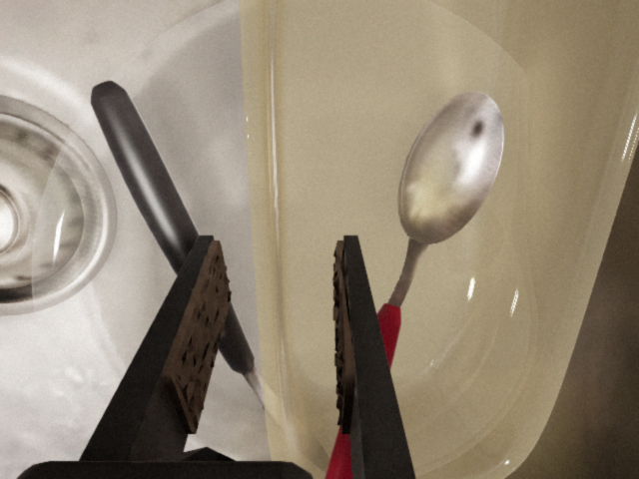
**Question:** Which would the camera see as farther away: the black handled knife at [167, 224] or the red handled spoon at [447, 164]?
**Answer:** red handled spoon

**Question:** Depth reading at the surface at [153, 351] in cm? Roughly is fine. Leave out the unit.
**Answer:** 8

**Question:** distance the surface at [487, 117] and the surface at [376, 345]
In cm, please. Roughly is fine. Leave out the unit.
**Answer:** 10

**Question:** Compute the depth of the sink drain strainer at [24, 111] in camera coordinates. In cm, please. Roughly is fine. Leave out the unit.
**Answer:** 14

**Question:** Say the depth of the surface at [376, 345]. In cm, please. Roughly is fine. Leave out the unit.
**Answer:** 8

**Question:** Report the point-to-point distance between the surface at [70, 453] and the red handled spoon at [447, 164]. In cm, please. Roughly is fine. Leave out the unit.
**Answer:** 21

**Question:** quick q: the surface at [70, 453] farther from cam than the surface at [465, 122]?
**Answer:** yes

